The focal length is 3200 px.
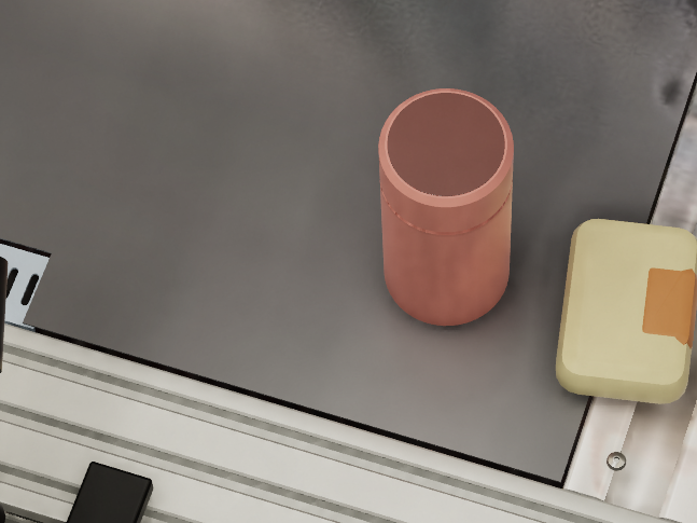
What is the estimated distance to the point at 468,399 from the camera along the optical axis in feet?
5.098

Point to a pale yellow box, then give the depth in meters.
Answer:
(616,344), 1.534 meters

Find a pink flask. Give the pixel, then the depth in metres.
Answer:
[481, 259], 1.513 metres

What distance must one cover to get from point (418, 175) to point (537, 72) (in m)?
0.195

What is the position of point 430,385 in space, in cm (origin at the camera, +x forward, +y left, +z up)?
(155.8, -4.0, -6.0)

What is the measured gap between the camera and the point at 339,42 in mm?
1645

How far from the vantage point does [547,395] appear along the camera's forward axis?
5.098 ft

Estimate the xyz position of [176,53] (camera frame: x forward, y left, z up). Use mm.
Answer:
(1645, 89, 107)

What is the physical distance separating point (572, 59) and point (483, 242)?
17.6cm

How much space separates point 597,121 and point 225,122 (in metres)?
0.188

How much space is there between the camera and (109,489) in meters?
1.527

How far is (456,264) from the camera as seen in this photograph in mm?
1508

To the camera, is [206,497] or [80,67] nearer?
[206,497]

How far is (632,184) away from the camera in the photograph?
1604 mm

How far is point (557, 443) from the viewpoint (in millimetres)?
1542

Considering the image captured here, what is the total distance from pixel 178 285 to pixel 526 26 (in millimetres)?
228

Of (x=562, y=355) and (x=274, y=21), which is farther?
(x=274, y=21)

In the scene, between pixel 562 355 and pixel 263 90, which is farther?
pixel 263 90

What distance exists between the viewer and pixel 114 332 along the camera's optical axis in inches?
62.03
